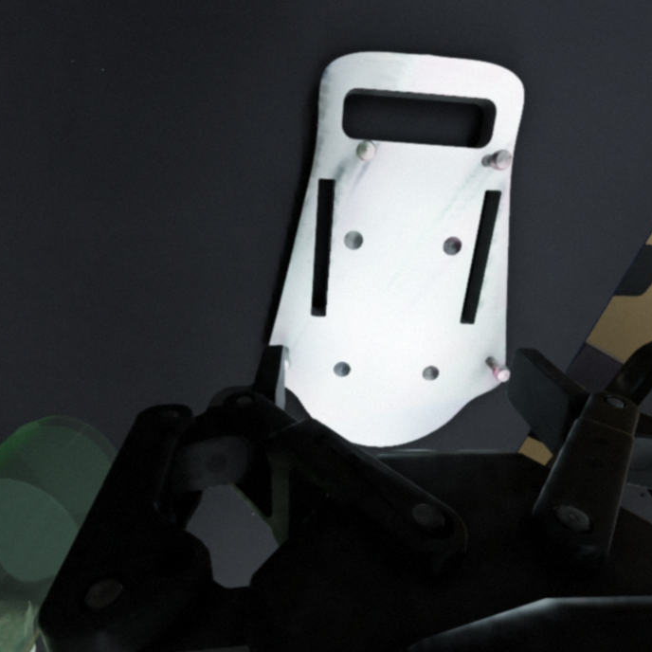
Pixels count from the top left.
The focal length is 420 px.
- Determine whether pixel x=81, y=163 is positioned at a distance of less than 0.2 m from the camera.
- No
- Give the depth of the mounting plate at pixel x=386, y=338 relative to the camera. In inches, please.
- Approx. 12 in
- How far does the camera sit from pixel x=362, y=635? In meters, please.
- Approx. 0.06 m
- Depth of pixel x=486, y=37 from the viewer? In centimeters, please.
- Approx. 27 cm
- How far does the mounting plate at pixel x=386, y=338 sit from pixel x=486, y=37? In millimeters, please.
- Approx. 207 mm
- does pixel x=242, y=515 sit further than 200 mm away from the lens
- Yes
